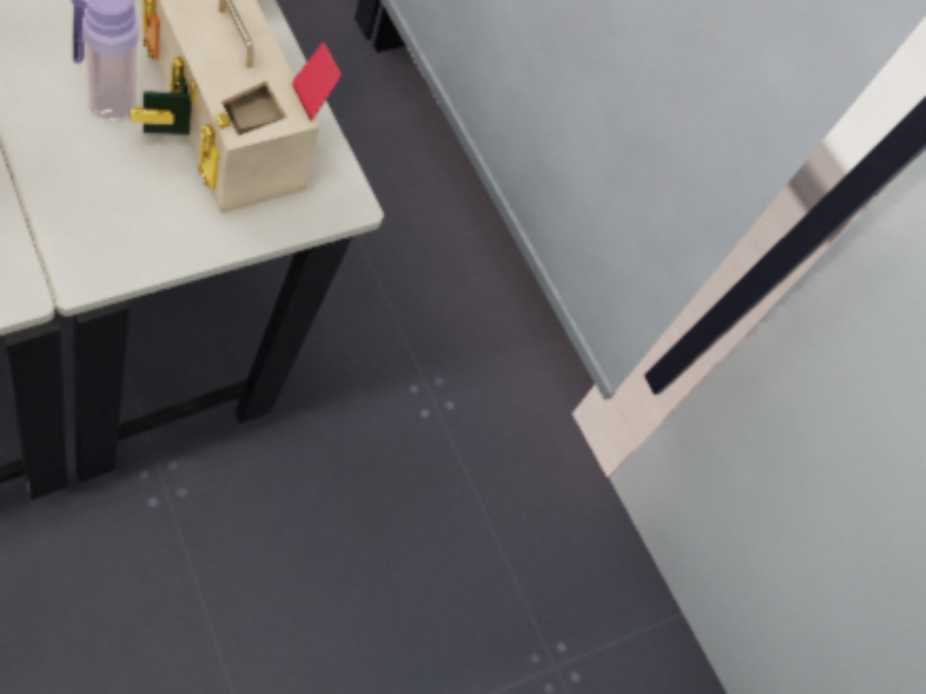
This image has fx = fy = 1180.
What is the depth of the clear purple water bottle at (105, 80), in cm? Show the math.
True size ≈ 6.0 cm
Opposite edges: (86, 80), (139, 80)
Size in the image = 139 − 86 = 53 px
Distance from the camera = focal length × true size ÷ size in the image = 1180 × 6.0 ÷ 53 = 133.6 cm
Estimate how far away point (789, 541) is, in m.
1.651
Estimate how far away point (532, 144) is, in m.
1.903
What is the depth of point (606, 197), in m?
1.745
